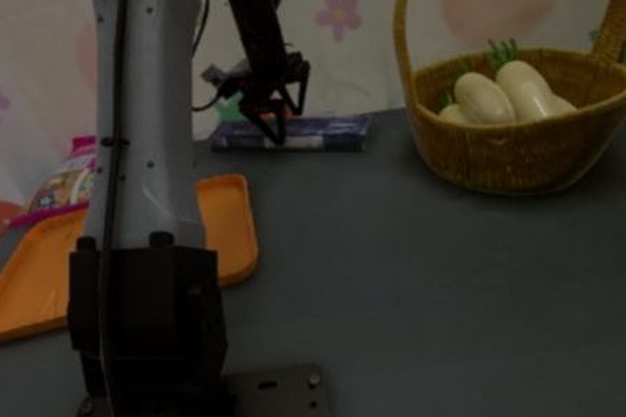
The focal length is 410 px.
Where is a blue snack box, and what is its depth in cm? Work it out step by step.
Position in the image: (245, 130)
Endpoints: (210, 134), (371, 134)
Size in pixels = 371 - 210 = 161 px
Real size ≈ 26.5 cm
Depth = focal length × real size / size in pixels = 410 × 26.5 / 161 = 67.5 cm
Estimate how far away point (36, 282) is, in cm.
49.4
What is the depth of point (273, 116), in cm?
76.1
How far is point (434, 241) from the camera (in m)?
0.435
